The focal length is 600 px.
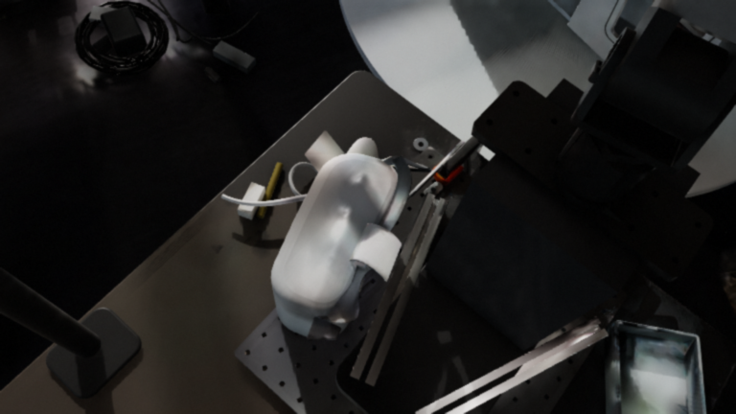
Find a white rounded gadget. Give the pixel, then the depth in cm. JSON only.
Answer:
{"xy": [341, 232], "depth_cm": 59.1}

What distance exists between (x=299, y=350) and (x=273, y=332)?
0.035 metres

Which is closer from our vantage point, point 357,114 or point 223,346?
point 223,346

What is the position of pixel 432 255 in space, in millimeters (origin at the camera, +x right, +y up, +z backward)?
(69, -52, -644)

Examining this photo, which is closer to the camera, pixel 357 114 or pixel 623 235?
pixel 623 235

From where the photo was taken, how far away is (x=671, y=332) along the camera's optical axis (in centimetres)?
68.9

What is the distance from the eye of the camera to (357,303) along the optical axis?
552mm

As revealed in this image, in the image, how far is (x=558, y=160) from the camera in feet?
1.587

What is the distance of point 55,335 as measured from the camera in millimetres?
552

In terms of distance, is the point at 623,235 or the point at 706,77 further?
the point at 623,235

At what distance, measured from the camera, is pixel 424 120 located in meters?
0.815

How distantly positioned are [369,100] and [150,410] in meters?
0.465

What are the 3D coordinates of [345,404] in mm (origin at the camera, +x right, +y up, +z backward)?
(-24, -210, -641)

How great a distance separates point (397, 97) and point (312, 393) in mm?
406

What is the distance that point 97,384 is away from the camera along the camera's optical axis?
63.3 cm

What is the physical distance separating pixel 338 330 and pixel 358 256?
7.1 cm

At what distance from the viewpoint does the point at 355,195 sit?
0.609 metres

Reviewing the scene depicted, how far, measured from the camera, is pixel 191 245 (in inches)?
28.05

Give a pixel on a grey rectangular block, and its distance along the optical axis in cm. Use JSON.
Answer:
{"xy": [239, 61], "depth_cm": 191.5}
